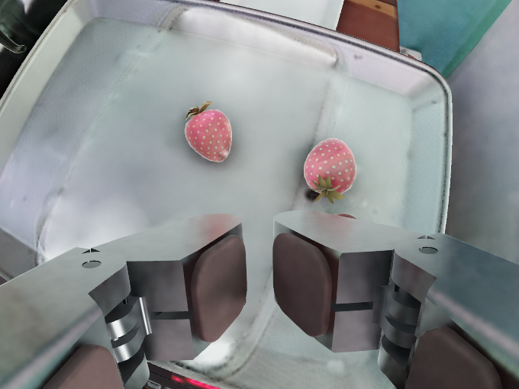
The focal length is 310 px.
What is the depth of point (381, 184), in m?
0.19
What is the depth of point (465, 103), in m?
0.51
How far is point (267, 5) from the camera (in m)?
0.38
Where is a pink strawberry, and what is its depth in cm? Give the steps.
Location: (332, 163)
Edge pixels: (320, 142), (340, 198)
Size in the image = √((340 - 320)² + (198 - 142)²) = 59 px
True size ≈ 3.4 cm
Distance from the camera = focal length · true size / size in the image = 310 · 3.4 / 59 = 17.9 cm
